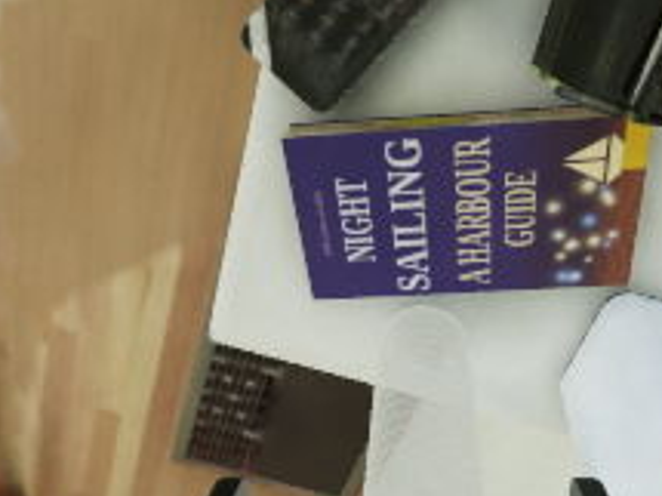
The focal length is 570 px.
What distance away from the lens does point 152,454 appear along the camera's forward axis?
1450 mm

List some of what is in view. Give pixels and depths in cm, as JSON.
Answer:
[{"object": "purple book", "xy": [537, 223], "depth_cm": 30.9}, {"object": "clear water bottle", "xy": [435, 460], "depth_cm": 25.5}]

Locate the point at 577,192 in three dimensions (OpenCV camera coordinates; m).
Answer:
(0.136, -0.029, 0.297)

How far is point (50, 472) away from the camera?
1.531 m

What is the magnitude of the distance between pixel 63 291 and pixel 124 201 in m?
0.264

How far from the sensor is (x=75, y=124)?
1.050 metres

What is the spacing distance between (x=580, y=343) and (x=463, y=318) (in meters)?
0.084

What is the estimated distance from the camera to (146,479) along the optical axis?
4.923ft

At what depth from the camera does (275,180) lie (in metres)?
0.348

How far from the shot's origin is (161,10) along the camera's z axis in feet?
3.072

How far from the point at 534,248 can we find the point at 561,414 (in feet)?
0.540

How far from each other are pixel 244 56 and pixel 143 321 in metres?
0.596

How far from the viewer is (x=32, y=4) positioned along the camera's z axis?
0.965 m

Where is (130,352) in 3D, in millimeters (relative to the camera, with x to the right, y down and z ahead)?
(-410, 234, 1291)

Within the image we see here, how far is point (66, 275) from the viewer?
1.211 meters
